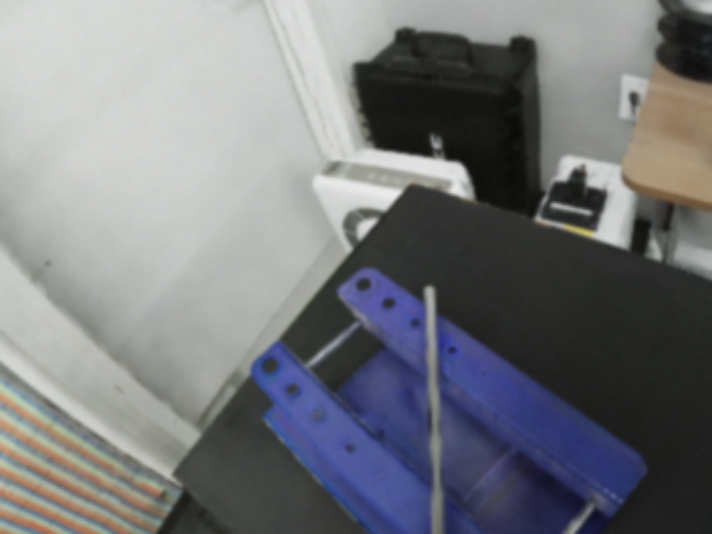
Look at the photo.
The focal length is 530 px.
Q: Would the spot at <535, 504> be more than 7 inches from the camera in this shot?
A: Yes.
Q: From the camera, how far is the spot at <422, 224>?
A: 17.1 inches.
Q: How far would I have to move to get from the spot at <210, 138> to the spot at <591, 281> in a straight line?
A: 44.8 inches.
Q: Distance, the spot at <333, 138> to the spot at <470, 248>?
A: 48.4 inches.
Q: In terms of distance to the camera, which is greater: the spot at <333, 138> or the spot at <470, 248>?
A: The spot at <333, 138>.
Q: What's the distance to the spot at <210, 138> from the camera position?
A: 50.9 inches.
